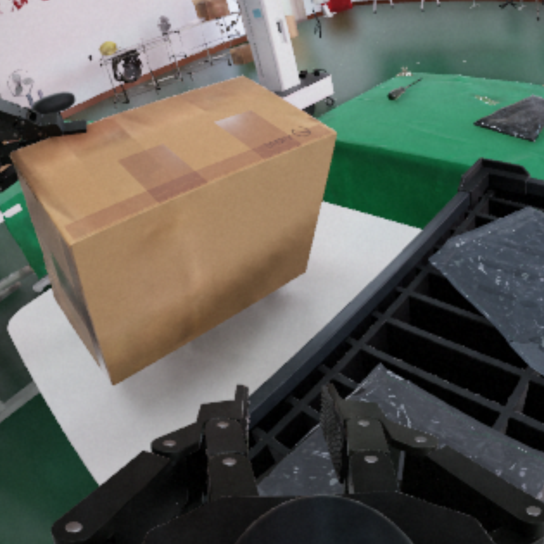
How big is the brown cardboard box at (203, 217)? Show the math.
Real size ≈ 33.2 cm
Opposite edges: (48, 273), (327, 173)
Apparent size = √((327 - 48)² + (273 - 173)²) = 296 px
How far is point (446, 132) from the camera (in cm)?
108.5
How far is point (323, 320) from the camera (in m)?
0.610
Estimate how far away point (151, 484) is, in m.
0.110
